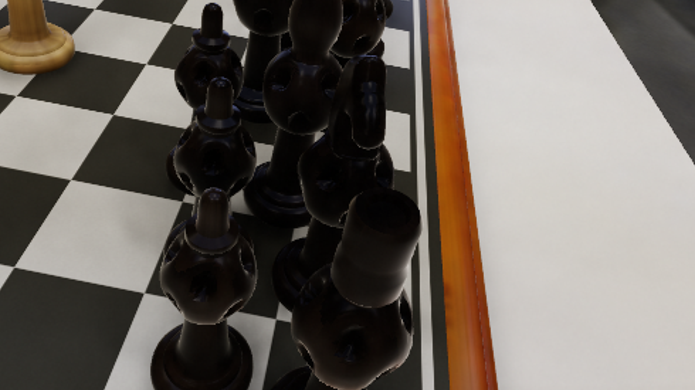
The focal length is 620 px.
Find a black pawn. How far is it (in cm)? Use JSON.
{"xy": [216, 355], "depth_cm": 15.3}
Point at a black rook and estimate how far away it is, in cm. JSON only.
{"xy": [366, 339], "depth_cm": 12.0}
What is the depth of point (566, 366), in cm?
19.9
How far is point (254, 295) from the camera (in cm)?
18.9
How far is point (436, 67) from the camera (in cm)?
31.2
